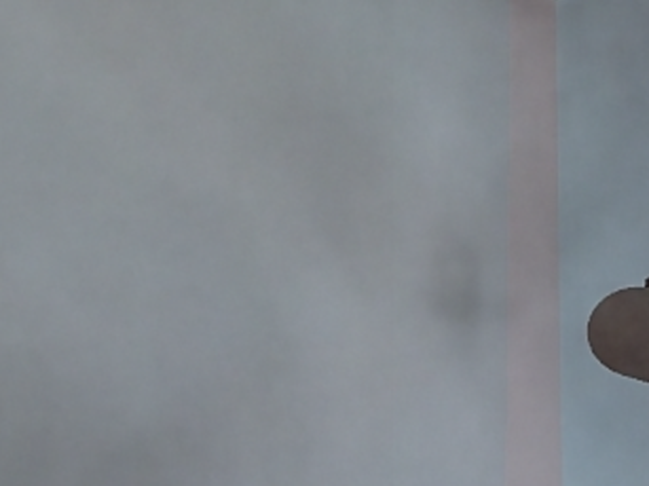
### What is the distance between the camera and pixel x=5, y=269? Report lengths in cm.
Roughly 12.3 centimeters.

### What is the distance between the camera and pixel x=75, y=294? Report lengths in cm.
Roughly 13.3 centimeters.

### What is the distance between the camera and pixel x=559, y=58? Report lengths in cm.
Roughly 26.7 centimeters.

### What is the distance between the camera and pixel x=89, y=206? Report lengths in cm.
Roughly 13.6 centimeters.

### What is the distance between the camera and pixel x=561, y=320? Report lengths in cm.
Roughly 26.4 centimeters.

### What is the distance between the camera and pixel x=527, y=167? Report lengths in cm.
Roughly 25.0 centimeters.

